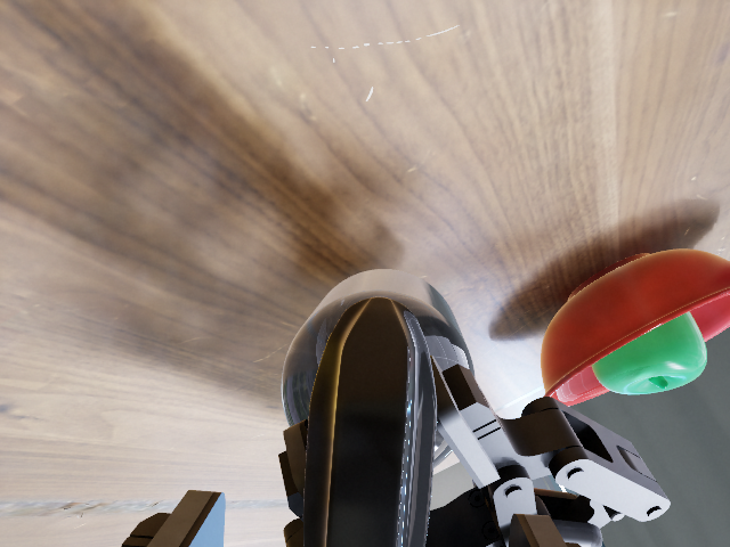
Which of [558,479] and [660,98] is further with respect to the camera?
[660,98]

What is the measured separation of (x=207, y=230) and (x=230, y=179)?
2.7cm

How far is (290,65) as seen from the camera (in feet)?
0.64

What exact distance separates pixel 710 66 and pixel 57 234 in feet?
0.81

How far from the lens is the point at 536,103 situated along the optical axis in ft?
0.87

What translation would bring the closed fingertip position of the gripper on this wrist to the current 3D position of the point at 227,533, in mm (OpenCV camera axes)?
(-134, 200, 585)

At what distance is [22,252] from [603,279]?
13.44 inches

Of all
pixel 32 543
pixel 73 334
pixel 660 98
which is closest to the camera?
pixel 73 334

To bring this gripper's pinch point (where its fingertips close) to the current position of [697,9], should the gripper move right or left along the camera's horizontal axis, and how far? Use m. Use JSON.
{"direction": "right", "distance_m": 0.113}

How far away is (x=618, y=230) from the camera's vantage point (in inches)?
16.70

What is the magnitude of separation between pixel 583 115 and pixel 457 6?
10.3 centimetres

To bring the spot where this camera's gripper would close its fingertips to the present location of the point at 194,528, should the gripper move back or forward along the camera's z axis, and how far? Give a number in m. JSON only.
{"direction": "back", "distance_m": 0.018}

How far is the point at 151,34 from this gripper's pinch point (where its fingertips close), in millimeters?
121

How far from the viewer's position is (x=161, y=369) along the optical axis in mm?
329

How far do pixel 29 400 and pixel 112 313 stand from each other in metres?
0.07

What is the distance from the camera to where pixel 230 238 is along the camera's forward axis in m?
0.26

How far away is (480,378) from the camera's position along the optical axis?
604mm

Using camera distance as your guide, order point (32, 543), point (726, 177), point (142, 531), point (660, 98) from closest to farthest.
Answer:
point (142, 531)
point (660, 98)
point (726, 177)
point (32, 543)

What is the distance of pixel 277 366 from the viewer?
386 millimetres

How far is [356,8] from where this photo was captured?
0.616 ft

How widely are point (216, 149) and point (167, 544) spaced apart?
12.1 cm

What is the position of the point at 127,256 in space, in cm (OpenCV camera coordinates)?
(-7.7, -0.5, 24.1)

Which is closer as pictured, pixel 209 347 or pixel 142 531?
pixel 142 531

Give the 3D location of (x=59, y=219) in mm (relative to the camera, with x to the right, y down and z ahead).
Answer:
(-86, -15, 211)

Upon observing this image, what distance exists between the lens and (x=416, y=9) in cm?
19.7

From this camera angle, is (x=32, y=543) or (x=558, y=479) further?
(x=32, y=543)

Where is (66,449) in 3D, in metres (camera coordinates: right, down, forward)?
(-0.145, 0.086, 0.365)
